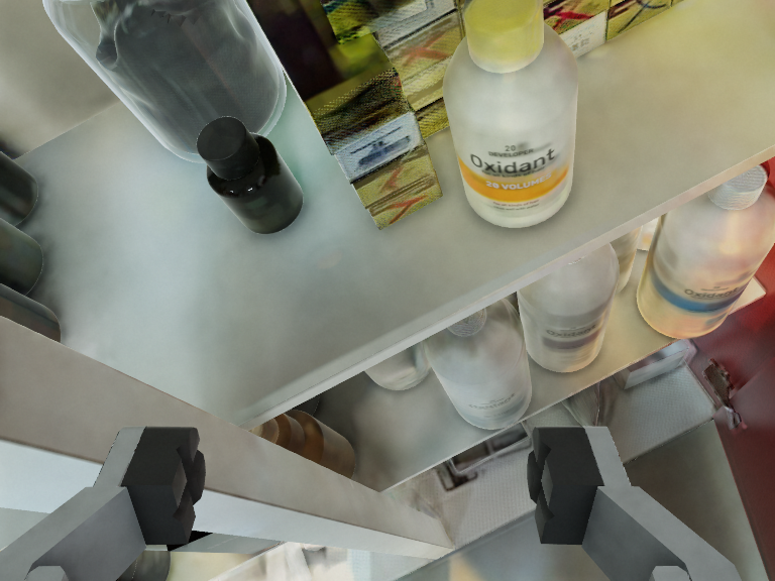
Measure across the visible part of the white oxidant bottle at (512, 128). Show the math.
Physical size ≈ 6.2 cm
Edge pixels: (453, 139), (576, 117)
Size in pixels = √((576 - 453)² + (139 - 117)²) = 125 px
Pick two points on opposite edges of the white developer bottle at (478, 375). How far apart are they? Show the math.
Physical size ≈ 8.4 cm
Edge pixels: (447, 392), (526, 350)
Size in pixels = √((526 - 447)² + (392 - 350)²) = 89 px
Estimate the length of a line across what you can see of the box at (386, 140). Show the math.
Physical size ≈ 4.8 cm
Edge pixels: (342, 170), (417, 120)
Size in pixels = √((417 - 342)² + (170 - 120)²) = 90 px
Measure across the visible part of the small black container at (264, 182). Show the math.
Physical size ≈ 4.4 cm
Edge pixels: (229, 208), (287, 166)
Size in pixels = √((287 - 229)² + (208 - 166)²) = 72 px
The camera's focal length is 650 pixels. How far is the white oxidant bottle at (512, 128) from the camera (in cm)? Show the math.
Depth = focal length · physical size / size in pixels = 650 · 6.2 / 125 = 32.2 cm
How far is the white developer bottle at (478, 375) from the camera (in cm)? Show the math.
Depth = focal length · physical size / size in pixels = 650 · 8.4 / 89 = 61.3 cm
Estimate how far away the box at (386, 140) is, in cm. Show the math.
Depth = focal length · physical size / size in pixels = 650 · 4.8 / 90 = 34.7 cm
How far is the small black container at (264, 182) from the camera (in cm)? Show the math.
Depth = focal length · physical size / size in pixels = 650 · 4.4 / 72 = 39.7 cm
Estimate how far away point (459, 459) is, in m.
1.016
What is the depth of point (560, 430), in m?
0.132
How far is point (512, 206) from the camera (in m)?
0.367
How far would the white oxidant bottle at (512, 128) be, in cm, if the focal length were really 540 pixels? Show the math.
Depth = focal length · physical size / size in pixels = 540 · 6.2 / 125 = 26.8 cm
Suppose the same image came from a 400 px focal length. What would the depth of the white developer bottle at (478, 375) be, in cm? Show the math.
Depth = focal length · physical size / size in pixels = 400 · 8.4 / 89 = 37.8 cm
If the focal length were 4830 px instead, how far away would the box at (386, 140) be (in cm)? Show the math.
Depth = focal length · physical size / size in pixels = 4830 · 4.8 / 90 = 257.6 cm
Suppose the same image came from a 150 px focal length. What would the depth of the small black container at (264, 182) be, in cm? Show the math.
Depth = focal length · physical size / size in pixels = 150 · 4.4 / 72 = 9.2 cm
